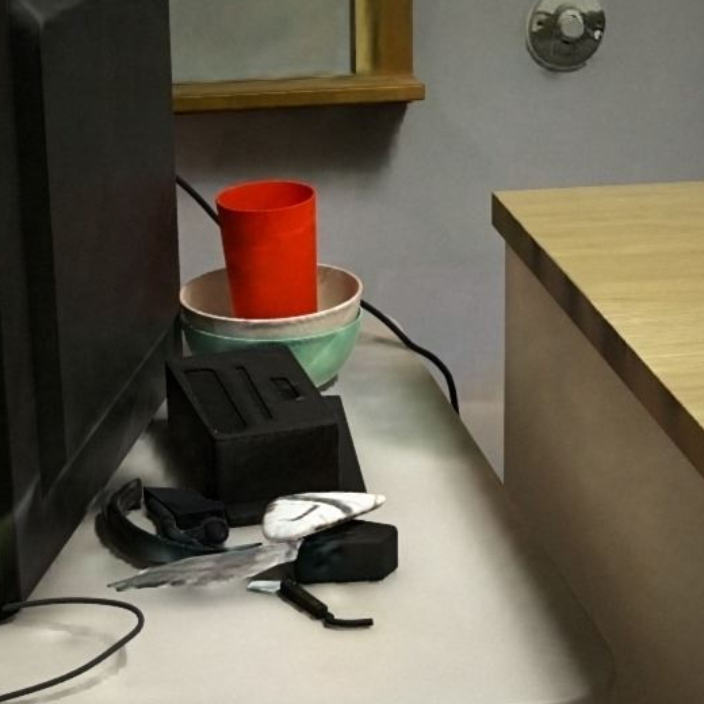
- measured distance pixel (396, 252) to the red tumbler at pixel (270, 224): 34 centimeters.
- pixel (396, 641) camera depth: 112 centimeters.
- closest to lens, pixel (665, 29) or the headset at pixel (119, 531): The headset at pixel (119, 531).
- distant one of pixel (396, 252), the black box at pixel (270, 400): Pixel (396, 252).
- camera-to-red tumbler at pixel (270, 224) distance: 147 centimeters.
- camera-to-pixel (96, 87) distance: 122 centimeters.
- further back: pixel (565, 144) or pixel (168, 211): Pixel (565, 144).
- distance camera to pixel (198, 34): 169 centimeters.
